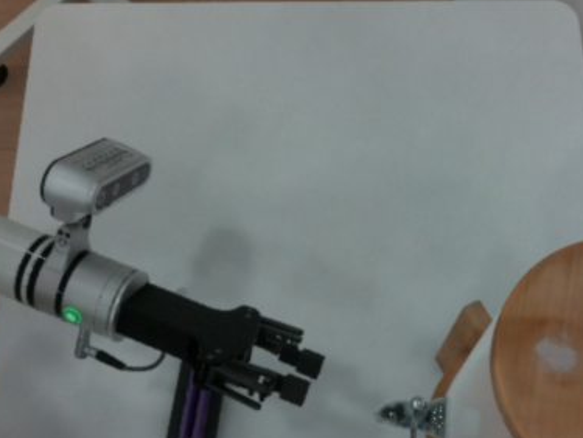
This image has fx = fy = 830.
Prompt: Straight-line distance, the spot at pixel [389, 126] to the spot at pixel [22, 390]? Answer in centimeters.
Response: 44.7

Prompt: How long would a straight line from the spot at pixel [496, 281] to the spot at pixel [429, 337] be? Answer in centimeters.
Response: 8.8

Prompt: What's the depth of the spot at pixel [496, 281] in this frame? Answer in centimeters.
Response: 79.7

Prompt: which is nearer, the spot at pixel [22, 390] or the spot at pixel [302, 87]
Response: spot at pixel [22, 390]

